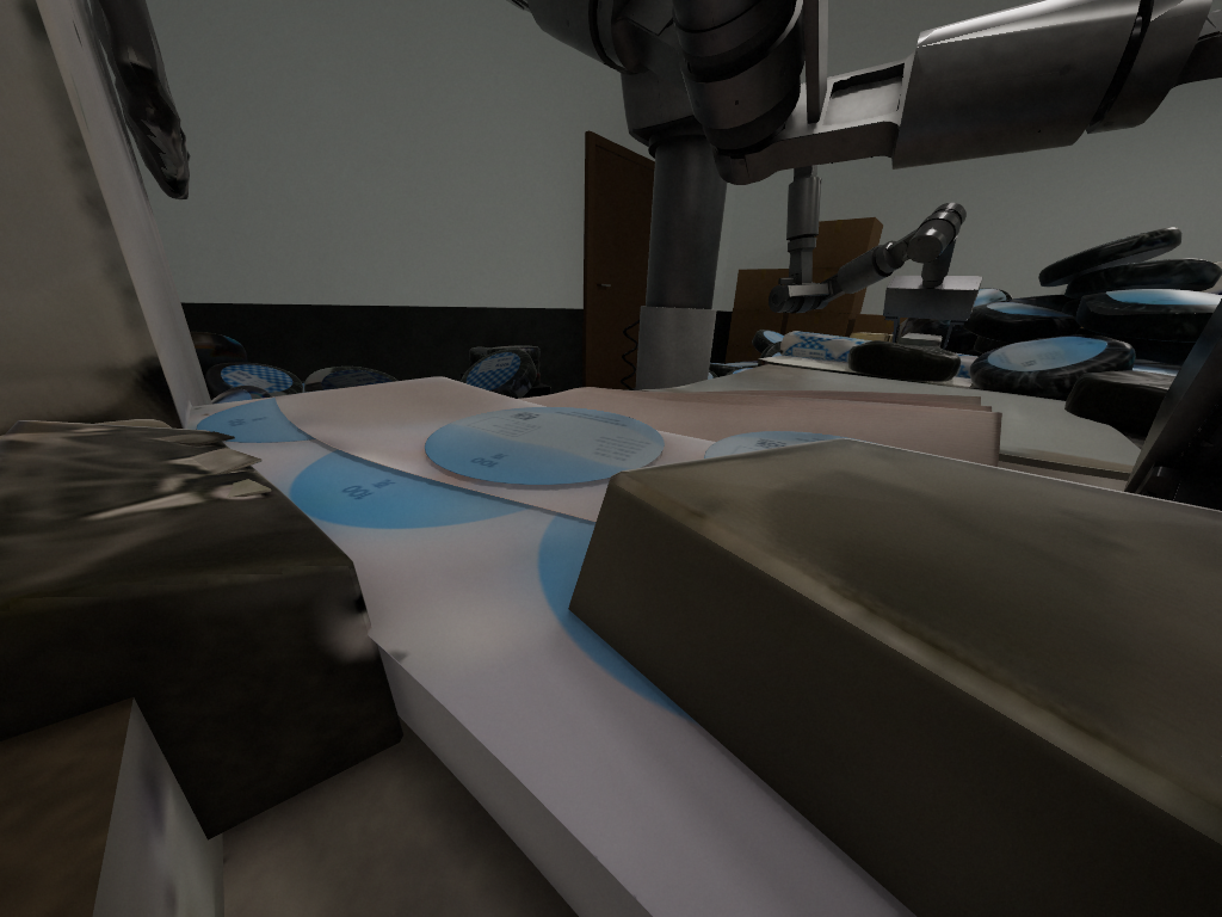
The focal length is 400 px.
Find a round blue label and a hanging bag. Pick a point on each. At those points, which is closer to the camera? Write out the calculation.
Round blue label: pixel (582, 436), depth ≈ 26.6 cm
Hanging bag: pixel (125, 55), depth ≈ 35.5 cm
Comparison: 26.6 < 35.5
Answer: round blue label
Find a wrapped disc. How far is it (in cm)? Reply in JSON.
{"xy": [1131, 314], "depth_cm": 69.5}
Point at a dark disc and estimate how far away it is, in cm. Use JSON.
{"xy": [920, 368], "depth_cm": 78.5}
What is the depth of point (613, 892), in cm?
7.7
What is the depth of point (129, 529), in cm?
10.2
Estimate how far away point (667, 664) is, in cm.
9.6
